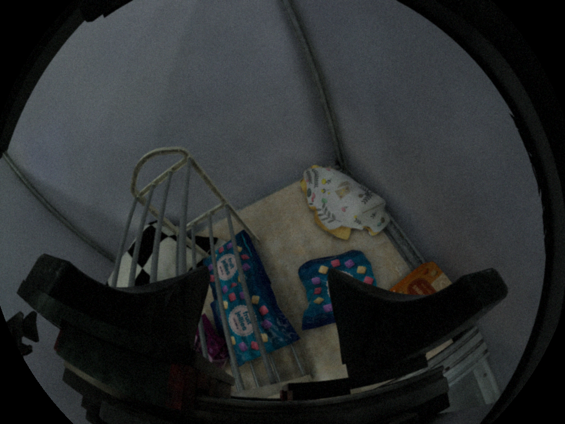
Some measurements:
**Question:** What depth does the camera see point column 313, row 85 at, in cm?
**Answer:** 57.2

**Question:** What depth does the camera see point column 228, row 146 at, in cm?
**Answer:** 64.4

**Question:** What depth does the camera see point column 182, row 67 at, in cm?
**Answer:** 43.2

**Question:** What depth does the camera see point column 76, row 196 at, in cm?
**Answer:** 53.8

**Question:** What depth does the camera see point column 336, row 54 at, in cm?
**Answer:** 38.5

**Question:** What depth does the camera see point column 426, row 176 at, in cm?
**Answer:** 33.0

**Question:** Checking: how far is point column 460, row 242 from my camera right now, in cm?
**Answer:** 28.6

